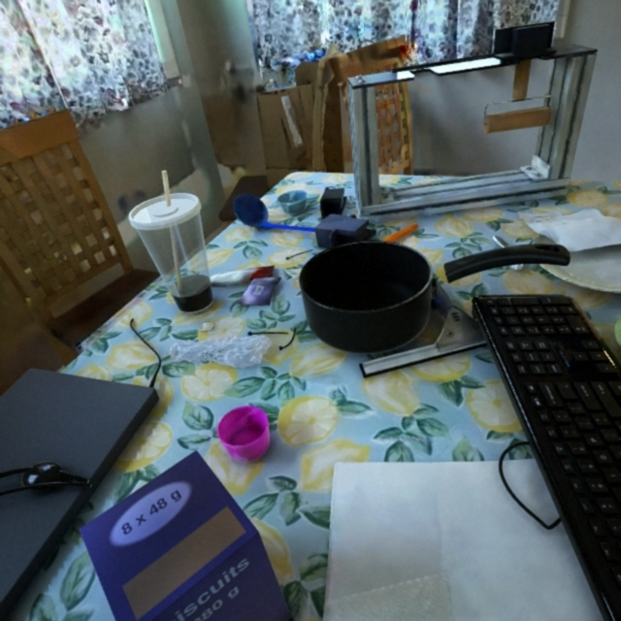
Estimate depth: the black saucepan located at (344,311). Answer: About 58.5 centimetres.
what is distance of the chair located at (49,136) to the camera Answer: About 134.1 centimetres.
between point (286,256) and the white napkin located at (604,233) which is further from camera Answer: Point (286,256).
